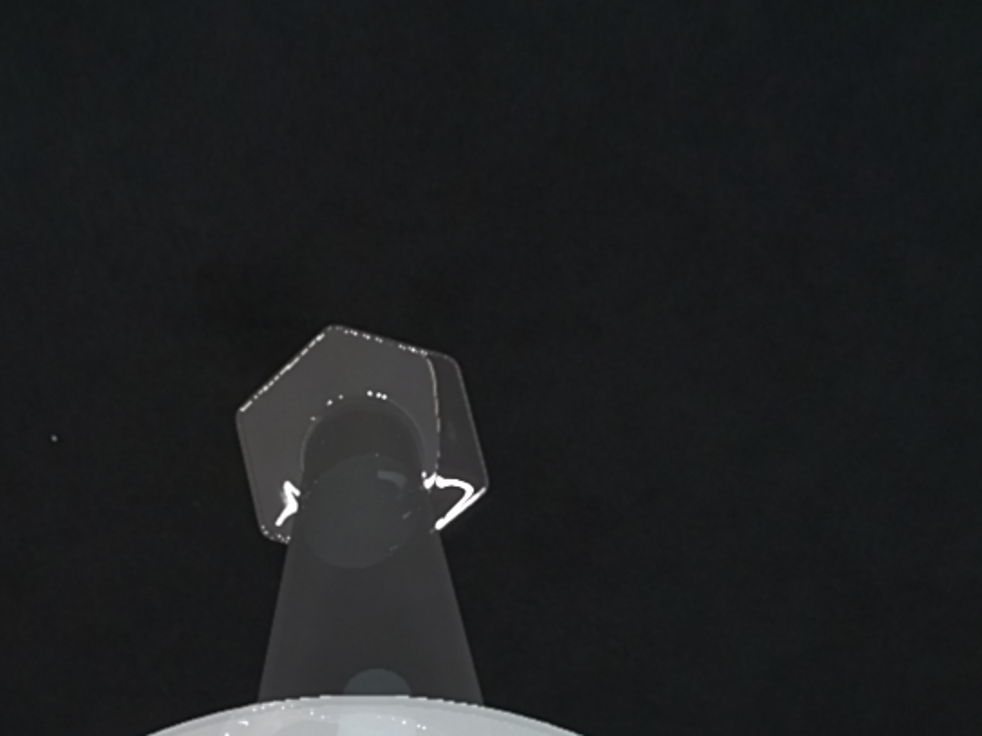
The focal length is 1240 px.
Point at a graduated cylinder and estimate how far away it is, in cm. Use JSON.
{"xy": [373, 463], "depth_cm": 22.5}
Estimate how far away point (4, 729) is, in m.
0.32
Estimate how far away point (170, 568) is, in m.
0.31
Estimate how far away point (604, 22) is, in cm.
29.4
